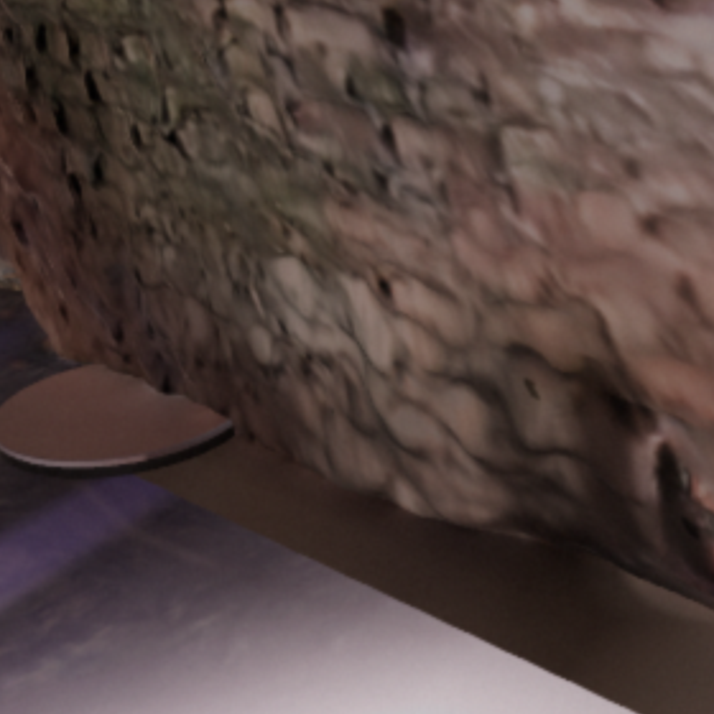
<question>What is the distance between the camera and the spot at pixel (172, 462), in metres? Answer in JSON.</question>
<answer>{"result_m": 2.08}</answer>
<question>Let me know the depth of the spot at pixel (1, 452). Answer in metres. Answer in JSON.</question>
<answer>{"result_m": 2.14}</answer>
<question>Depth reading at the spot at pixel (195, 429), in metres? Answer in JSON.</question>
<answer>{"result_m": 2.12}</answer>
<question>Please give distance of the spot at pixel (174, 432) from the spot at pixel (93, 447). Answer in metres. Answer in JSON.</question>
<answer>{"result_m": 0.13}</answer>
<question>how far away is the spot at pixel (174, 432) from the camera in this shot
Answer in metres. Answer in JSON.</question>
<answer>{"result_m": 2.11}</answer>
